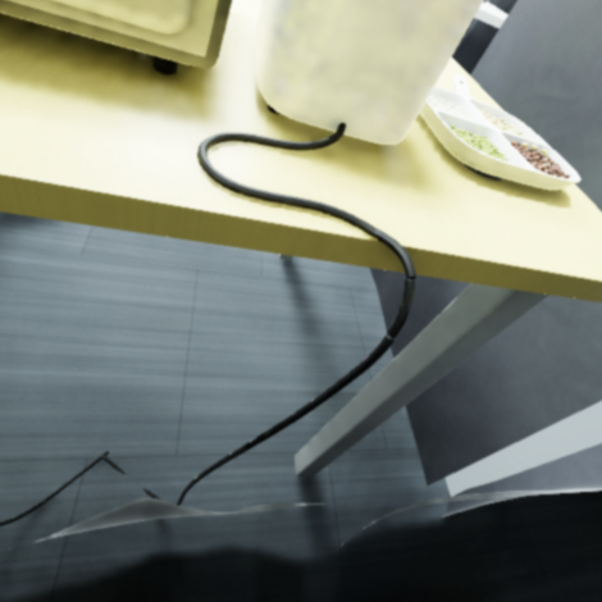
> Along the viewing direction, how far away is the spot at pixel (452, 163)? Tell me briefly.
Around 32.8 cm.
> Along the viewing direction, how far away is the white compartment dish located at (511, 149)? Tell me briefly.
Around 33.8 cm.
> Along the viewing direction, how far away is the spot at pixel (390, 255)? Tell me briefly.
Around 23.5 cm.
> Along the viewing direction, how far away is the spot at pixel (142, 507)? Tell me briefly.
Around 41.5 cm.
